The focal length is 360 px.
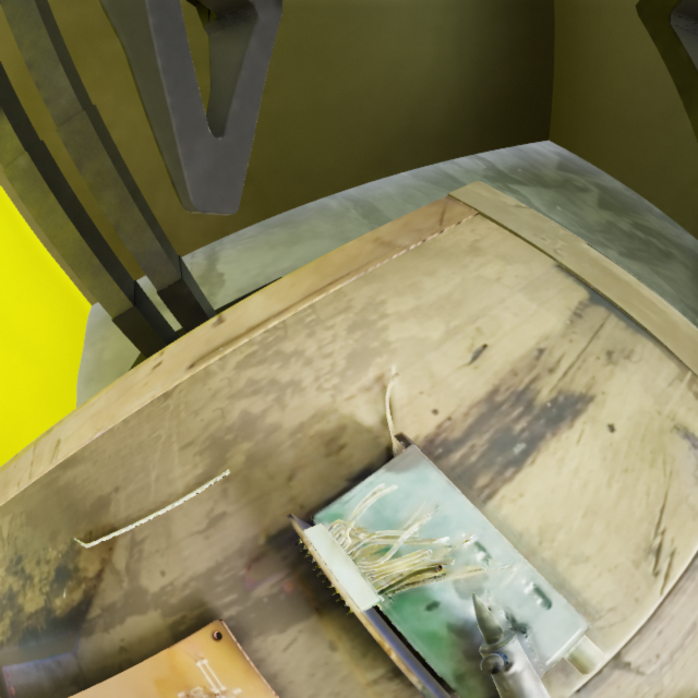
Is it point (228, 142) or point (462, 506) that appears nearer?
point (228, 142)

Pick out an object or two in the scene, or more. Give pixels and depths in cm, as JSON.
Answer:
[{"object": "green rectangular box", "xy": [368, 537], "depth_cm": 8.2}]

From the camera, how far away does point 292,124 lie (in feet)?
4.629

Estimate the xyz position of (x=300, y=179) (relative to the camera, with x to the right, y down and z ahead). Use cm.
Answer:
(-23.9, -83.5, 163.4)

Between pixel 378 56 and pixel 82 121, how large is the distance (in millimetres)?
1508

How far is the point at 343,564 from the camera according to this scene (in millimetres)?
84

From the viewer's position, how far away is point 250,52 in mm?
61

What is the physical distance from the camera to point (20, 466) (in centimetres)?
14.7

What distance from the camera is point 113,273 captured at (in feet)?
1.558

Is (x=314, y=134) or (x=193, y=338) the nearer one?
(x=193, y=338)

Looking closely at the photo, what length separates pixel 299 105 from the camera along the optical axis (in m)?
1.349

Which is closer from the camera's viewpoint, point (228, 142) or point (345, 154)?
point (228, 142)

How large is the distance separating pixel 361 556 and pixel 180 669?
8.0 cm

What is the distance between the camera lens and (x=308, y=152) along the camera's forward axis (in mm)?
1539

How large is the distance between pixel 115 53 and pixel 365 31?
106.4cm

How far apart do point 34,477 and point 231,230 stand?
68.99 inches

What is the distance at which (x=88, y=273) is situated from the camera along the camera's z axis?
435mm

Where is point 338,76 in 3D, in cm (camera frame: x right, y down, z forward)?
(-4.6, -121.8, 129.8)
